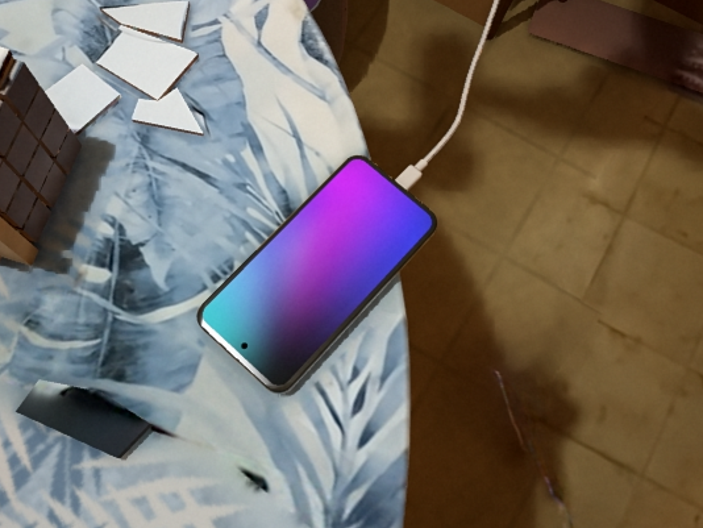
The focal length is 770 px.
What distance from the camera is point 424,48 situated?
139.3 centimetres

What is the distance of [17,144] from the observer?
0.443m

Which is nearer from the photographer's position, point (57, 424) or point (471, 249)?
point (57, 424)

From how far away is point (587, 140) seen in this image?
52.89 inches

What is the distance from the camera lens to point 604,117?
4.453ft

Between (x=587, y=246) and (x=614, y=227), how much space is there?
6.0 cm

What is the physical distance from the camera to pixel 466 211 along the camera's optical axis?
1299 millimetres

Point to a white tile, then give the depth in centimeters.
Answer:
[171,26], 54.6 centimeters

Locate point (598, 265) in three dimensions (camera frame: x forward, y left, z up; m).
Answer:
(1.274, -0.409, -0.002)

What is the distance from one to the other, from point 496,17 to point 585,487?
2.603 feet

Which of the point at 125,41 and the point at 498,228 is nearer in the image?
the point at 125,41

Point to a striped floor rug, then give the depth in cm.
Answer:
(693, 63), 137.1 cm

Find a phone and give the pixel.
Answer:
(356, 220)

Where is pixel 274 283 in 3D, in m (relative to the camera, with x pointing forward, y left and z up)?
(0.484, 0.048, -0.012)

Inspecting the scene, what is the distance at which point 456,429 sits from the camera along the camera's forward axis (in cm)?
118.9

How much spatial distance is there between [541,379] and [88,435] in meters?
0.887

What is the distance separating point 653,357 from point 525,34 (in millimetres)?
617

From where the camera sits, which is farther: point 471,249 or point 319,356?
point 471,249

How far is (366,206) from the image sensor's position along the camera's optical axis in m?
0.501

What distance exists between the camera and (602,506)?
1.159m
